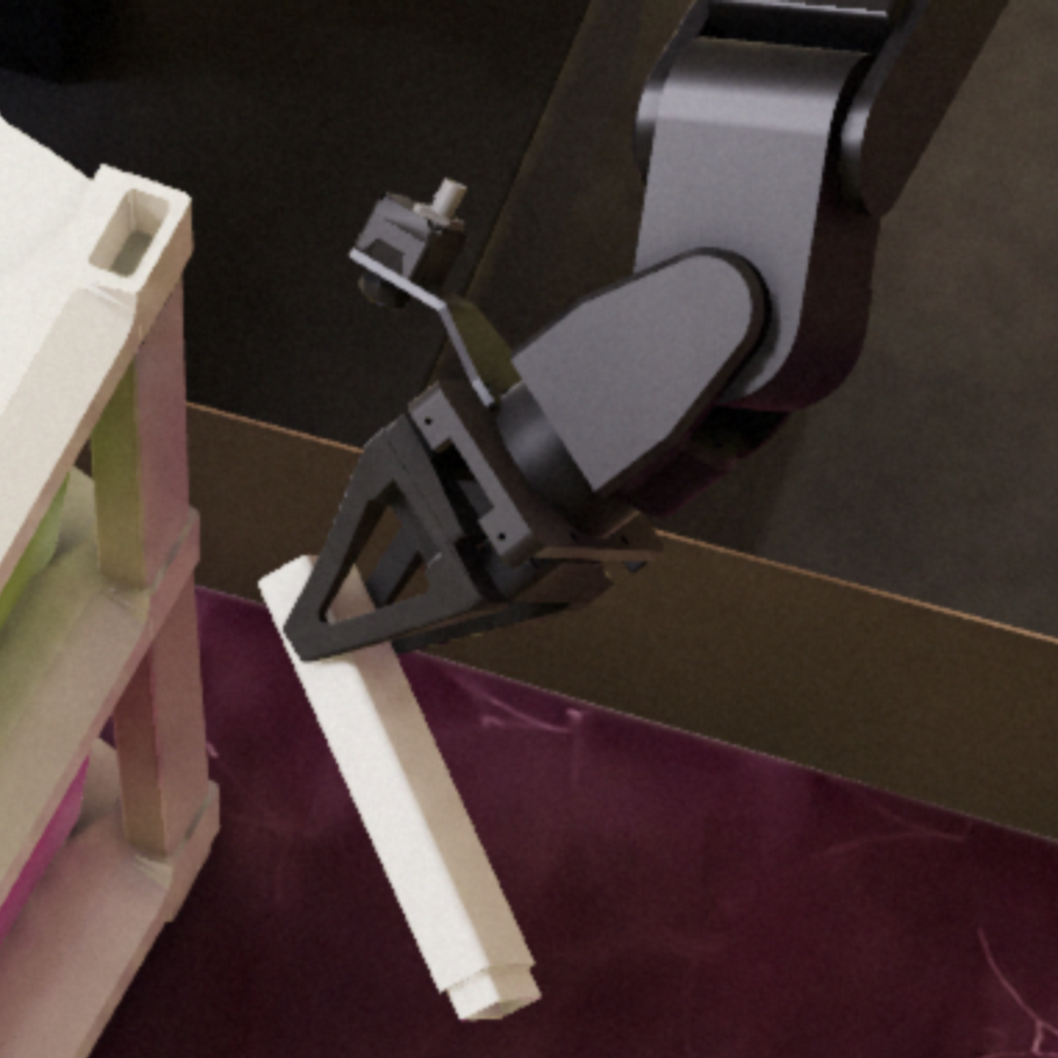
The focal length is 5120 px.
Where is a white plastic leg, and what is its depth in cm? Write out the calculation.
Position in the image: (467, 903)
Endpoints: (298, 558), (504, 1015)
Span in the image = √((504 − 298)² + (1015 − 558)²) = 501 px
Real span ≈ 16.6 cm
Depth = focal length × real span / span in the image = 5120 × 16.6 / 501 = 169.6 cm
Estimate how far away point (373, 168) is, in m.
2.540
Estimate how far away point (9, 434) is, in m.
1.670
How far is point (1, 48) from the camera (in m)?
2.568
